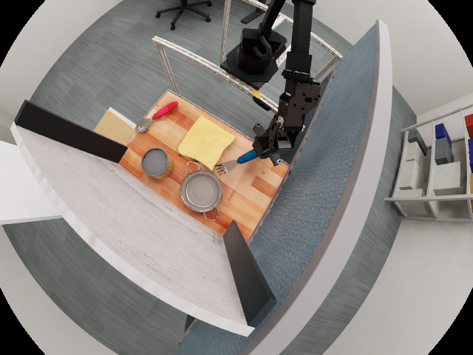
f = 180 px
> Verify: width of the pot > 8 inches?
No.
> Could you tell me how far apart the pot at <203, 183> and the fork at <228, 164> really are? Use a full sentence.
Taking depth into account, the pot at <203, 183> and the fork at <228, 164> are 3 inches apart.
